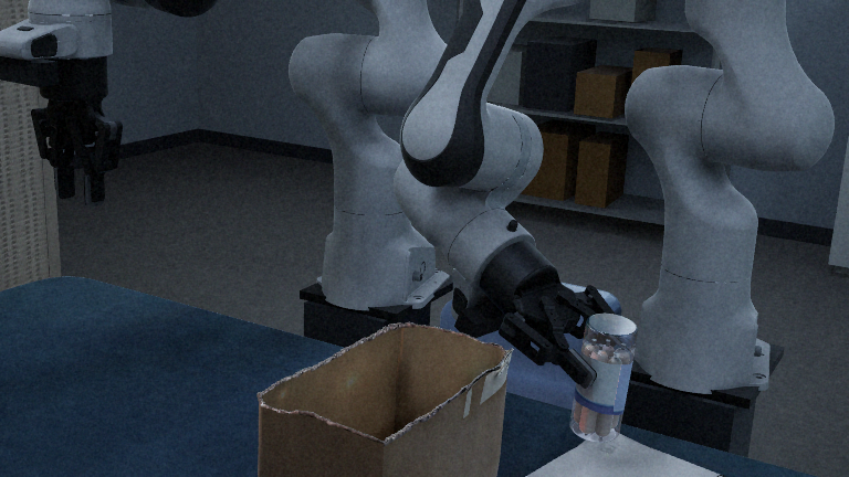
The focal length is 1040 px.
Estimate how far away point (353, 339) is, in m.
1.523
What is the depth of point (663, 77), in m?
1.258
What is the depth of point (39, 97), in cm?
213.1
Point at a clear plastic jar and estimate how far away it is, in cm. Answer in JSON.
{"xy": [608, 405], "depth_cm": 104.3}
